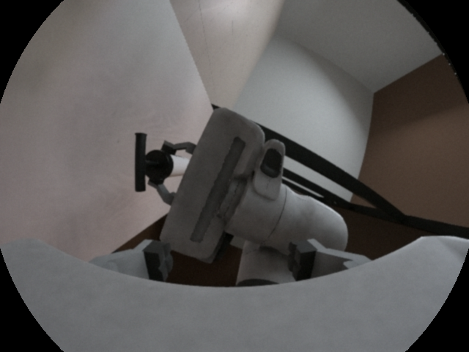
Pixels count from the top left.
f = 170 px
Measured from the fingertips, the white air pump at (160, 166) is 14.4 centimeters away.
To grasp point (136, 220), the jaws have to slide left.
The displacement from the fingertips to point (151, 97) in the end-effector frame is 13.1 centimeters to the left, 17.0 centimeters up and 15.9 centimeters forward.
The side of the gripper that point (248, 247) is on is the right.
Point (248, 247) lies ahead of the gripper tips, along the gripper axis, by 16.1 centimeters.
Along where the gripper points, the separation between its tips and point (136, 220) is 29.5 centimeters.
